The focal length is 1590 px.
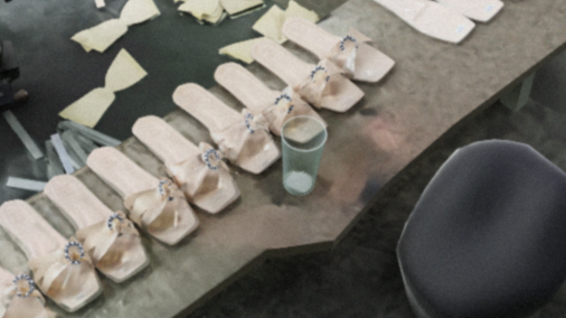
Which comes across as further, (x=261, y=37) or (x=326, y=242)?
(x=261, y=37)

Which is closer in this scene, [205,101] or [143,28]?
[205,101]

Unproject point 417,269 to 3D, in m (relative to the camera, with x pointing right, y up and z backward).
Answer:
(0.233, -0.191, -2.747)

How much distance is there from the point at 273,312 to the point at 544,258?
0.502m

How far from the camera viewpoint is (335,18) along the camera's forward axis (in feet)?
10.129

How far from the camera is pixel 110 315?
263.3cm

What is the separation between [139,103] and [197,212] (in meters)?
0.468

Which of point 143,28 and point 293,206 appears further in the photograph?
point 143,28

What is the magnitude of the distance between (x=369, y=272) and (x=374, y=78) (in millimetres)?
362

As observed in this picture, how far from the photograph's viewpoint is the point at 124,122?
3.142 metres

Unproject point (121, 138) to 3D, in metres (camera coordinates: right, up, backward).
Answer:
(-0.316, 0.040, -3.116)

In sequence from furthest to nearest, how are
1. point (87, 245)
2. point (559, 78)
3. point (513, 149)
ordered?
point (559, 78), point (513, 149), point (87, 245)

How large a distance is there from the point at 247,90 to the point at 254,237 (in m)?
0.331

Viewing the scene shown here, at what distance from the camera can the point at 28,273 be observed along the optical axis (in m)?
2.676

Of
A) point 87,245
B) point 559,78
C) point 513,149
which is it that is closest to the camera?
point 87,245

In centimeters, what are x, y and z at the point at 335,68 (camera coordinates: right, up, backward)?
(9.7, 16.7, -295.4)

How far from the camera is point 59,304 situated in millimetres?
2629

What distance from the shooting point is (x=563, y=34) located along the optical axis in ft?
10.157

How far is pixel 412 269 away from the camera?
2.754 metres

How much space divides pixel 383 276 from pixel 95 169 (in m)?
0.569

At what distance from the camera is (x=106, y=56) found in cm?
324.9

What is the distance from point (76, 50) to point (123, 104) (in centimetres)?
17.4

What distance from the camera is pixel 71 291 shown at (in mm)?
2646
